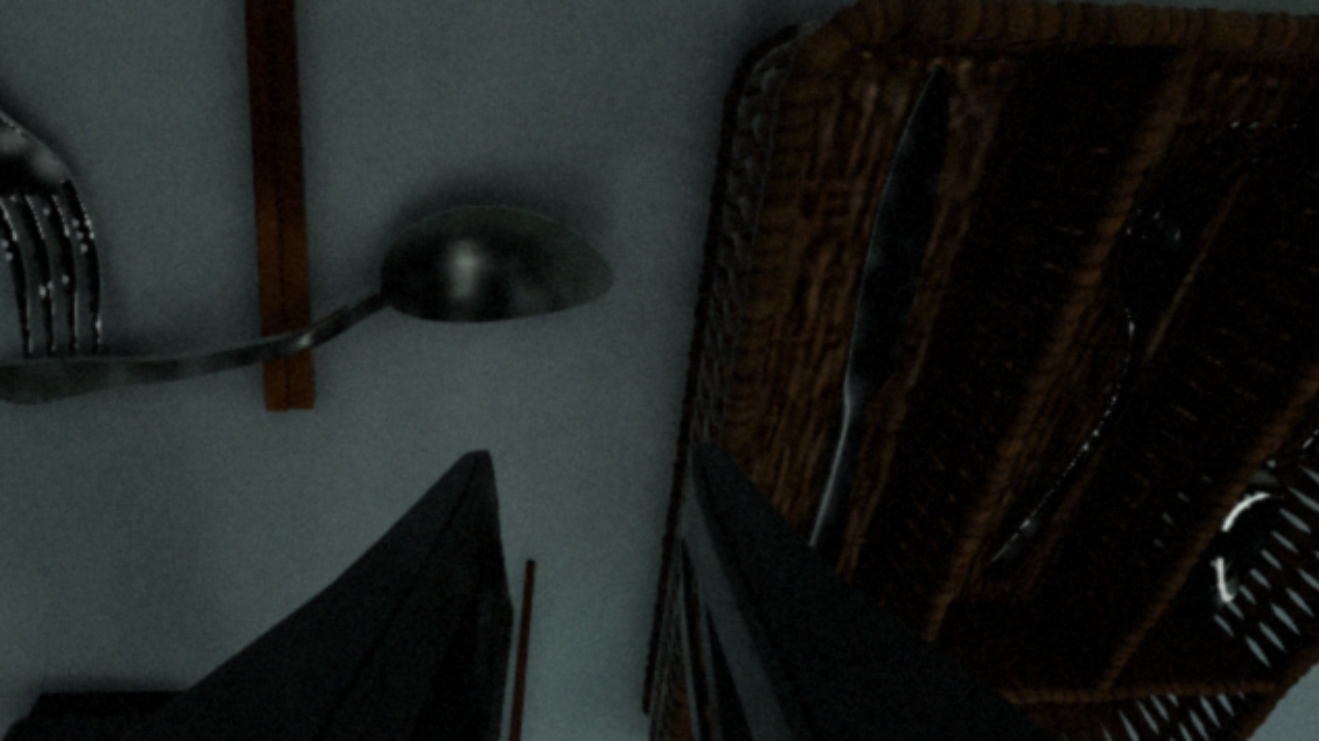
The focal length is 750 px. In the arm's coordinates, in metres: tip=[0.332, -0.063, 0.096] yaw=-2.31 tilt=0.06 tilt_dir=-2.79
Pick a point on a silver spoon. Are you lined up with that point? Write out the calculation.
Silver spoon: at (487, 243)
Where the gripper would land: (564, 164)
Gap right in the image ≈ -0.024 m
Gap up in the image ≈ -0.022 m
Image right, in the arm's axes = (cos(yaw), sin(yaw)) = (cos(-2.31), sin(-2.31)) = (-0.674, -0.739)
Image up, in the arm's axes = (-sin(yaw), cos(yaw)) = (0.739, -0.674)
Move = gap right × image right + gap up × image up = -0.024 × (-0.674, -0.739) + (-0.022) × (0.739, -0.674) = (0.000, 0.033) m
New position = tip + move = (0.332, -0.063) + (0.000, 0.033) = (0.332, -0.030) m
Distance to move = √(0.000² + 0.033²) = 0.033 m
Lined up (within 0.02 m)? 0.033 ≥ 0.02, so no
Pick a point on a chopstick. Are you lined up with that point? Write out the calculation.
Chopstick: at (289, 135)
Where the gripper would land: (564, 164)
Gap right in the image ≈ -0.068 m
Gap up in the image ≈ 0.014 m
Image right, in the arm's axes = (cos(yaw), sin(yaw)) = (cos(-2.31), sin(-2.31)) = (-0.674, -0.739)
Image up, in the arm's axes = (-sin(yaw), cos(yaw)) = (0.739, -0.674)
Move = gap right × image right + gap up × image up = -0.068 × (-0.674, -0.739) + 0.014 × (0.739, -0.674) = (0.056, 0.041) m
New position = tip + move = (0.332, -0.063) + (0.056, 0.041) = (0.388, -0.022) m
Distance to move = √(0.056² + 0.041²) = 0.069 m
Lined up (within 0.02 m)? 0.069 ≥ 0.02, so no
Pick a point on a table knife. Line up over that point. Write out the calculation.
Table knife: at (875, 310)
Where the gripper would land: (564, 164)
Gap right in the image ≈ 0.093 m
Gap up in the image ≈ -0.050 m
Image right, in the arm's axes = (cos(yaw), sin(yaw)) = (cos(-2.31), sin(-2.31)) = (-0.674, -0.739)
Image up, in the arm's axes = (-sin(yaw), cos(yaw)) = (0.739, -0.674)
Move = gap right × image right + gap up × image up = 0.093 × (-0.674, -0.739) + (-0.050) × (0.739, -0.674) = (-0.100, -0.035) m
New position = tip + move = (0.332, -0.063) + (-0.100, -0.035) = (0.232, -0.098) m
Distance to move = √((-0.100)² + (-0.035)²) = 0.106 m
Lined up to begin with (within 0.02 m)? 0.106 ≥ 0.02, so no
